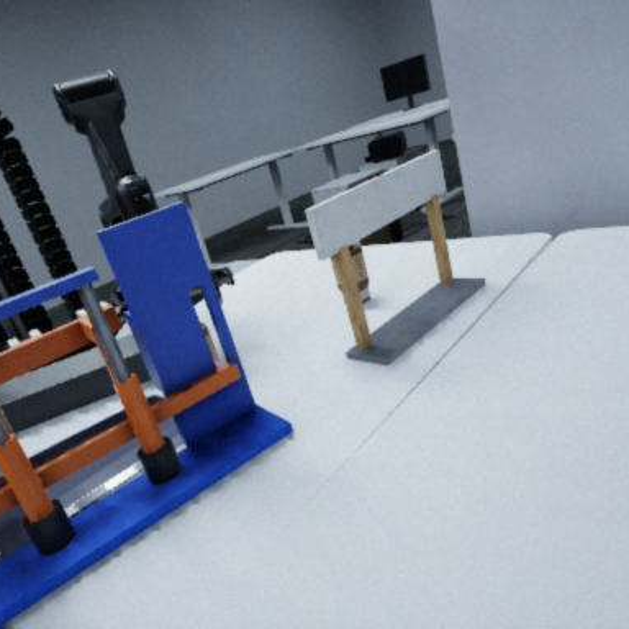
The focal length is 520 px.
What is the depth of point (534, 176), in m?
0.82
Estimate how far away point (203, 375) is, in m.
0.50
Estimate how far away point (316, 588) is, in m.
0.33
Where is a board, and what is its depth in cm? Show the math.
Location: (416, 187)
Edges: (361, 183), (427, 332)
Size in pixels = √((427 − 361)² + (332 − 183)²) = 163 px
True size ≈ 18.4 cm
Depth = focal length × true size ÷ size in pixels = 520 × 18.4 ÷ 163 = 58.7 cm
